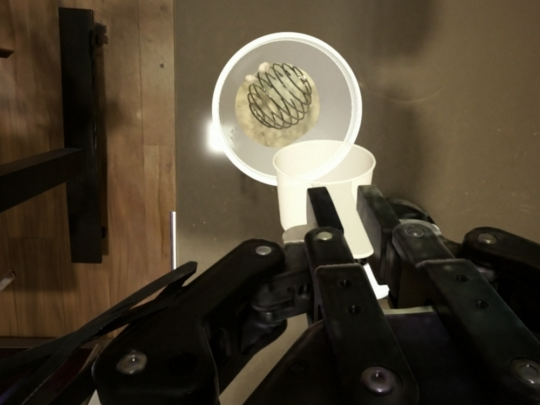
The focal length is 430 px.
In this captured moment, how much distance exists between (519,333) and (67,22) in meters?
1.28

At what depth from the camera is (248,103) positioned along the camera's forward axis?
376 mm

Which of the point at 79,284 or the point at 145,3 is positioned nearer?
the point at 145,3

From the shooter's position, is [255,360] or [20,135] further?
[20,135]

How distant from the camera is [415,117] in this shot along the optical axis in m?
0.39

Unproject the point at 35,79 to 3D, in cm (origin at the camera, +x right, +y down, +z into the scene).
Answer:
(-67.3, -35.3, 124.5)

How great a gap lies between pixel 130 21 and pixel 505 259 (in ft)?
4.29

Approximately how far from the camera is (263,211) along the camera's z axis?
1.335 ft

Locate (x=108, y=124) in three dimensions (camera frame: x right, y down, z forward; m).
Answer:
(-0.478, -0.232, 1.285)

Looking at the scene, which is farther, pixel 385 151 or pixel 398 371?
pixel 385 151

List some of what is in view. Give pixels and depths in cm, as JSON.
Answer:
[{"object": "bottle without lid", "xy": [235, 143], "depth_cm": 30.7}, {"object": "wire whisk ball", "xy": [310, 90], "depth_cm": 34.4}]

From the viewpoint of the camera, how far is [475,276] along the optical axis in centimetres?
9.6

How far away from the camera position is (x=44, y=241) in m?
1.36

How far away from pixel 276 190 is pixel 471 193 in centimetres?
18.7

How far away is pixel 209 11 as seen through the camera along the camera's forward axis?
0.36 meters

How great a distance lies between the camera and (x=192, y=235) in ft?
1.34

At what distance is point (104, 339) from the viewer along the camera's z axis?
1419mm

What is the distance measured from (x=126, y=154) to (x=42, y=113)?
0.26 m
